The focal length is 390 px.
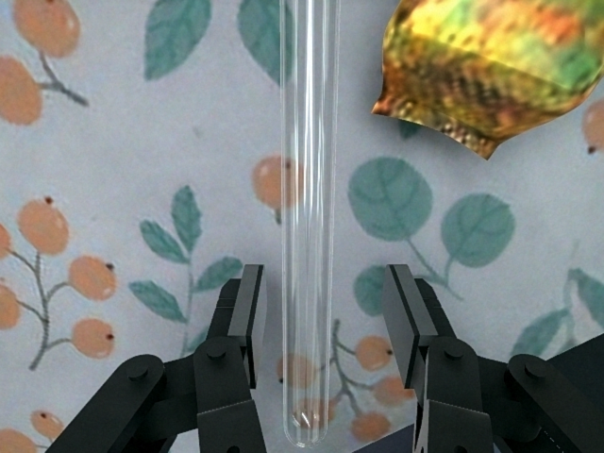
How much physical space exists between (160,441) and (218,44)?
128mm

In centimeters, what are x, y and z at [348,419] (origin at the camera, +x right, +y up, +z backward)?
(2.3, -9.3, -19.0)

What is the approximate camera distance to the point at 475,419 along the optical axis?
80 mm

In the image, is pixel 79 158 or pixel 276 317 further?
pixel 276 317

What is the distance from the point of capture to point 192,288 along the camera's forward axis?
0.17 metres

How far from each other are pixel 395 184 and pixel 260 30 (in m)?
0.08

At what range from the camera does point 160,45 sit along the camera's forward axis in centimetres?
14.2

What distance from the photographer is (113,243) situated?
0.534 feet

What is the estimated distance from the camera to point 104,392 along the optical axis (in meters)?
0.09

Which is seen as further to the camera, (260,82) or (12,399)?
(12,399)

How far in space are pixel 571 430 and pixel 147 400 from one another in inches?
3.64

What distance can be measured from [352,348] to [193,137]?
114 millimetres

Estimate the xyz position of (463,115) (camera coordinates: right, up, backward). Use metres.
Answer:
(0.048, 0.033, -0.118)

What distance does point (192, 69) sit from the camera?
0.475ft

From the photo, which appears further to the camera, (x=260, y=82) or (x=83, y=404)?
(x=83, y=404)

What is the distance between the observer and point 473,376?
0.10 metres

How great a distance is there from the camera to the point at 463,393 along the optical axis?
9.1 centimetres

